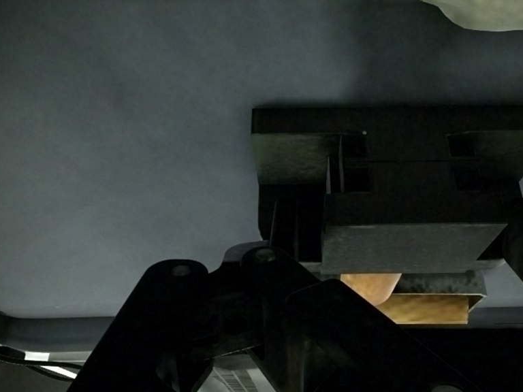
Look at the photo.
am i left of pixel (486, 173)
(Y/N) Y
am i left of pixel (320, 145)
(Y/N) N
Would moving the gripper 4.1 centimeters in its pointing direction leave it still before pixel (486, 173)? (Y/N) N
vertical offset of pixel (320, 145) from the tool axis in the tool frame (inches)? It's 1.0 inches up in the gripper's frame.
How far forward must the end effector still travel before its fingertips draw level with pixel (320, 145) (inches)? Still 0.2 inches.
